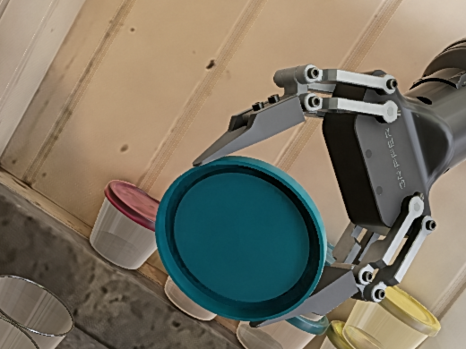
nearest pick (the blue lid located at column 222, row 212, the red lid located at column 139, row 203): the blue lid
object width the blue lid located at column 222, row 212: 82 millimeters
